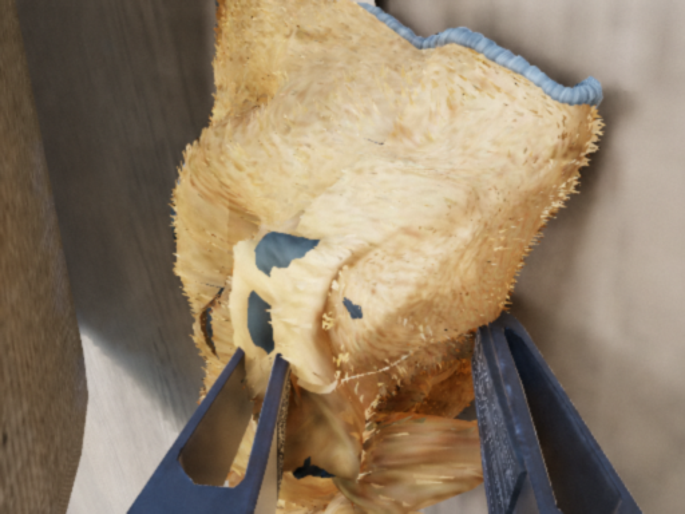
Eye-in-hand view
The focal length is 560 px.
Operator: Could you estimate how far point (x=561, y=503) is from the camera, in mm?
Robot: about 93 mm
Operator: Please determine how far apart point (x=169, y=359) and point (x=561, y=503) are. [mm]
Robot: about 268 mm
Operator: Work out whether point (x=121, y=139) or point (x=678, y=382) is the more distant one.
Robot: point (x=121, y=139)
